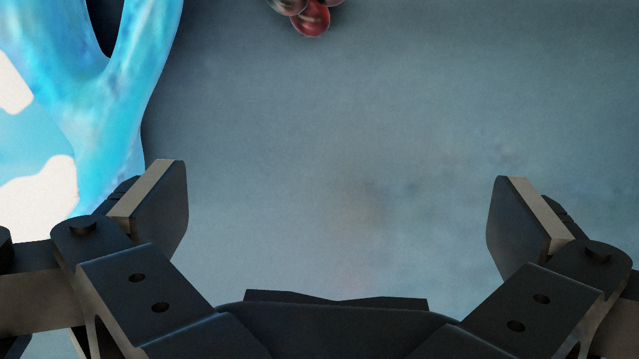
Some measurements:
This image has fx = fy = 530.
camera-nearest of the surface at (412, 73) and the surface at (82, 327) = The surface at (82, 327)
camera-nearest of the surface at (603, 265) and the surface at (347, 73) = The surface at (603, 265)
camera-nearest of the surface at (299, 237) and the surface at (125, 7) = The surface at (125, 7)
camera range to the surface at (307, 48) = 0.254 m
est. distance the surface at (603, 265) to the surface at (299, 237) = 0.207 m
